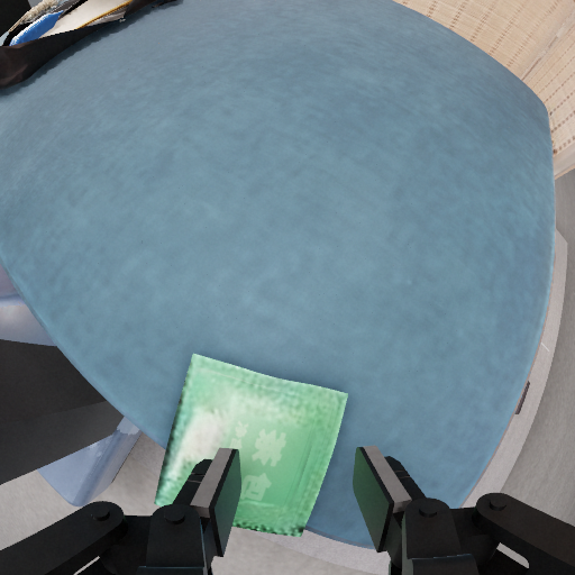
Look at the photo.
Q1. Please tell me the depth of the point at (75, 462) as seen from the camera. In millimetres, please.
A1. 459 mm.

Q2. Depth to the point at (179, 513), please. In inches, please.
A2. 2 in.

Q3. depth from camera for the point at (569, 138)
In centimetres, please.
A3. 22 cm.

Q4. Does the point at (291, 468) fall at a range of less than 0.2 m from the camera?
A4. Yes.

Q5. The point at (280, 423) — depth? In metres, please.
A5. 0.13 m.

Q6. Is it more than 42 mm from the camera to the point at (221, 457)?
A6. Yes.

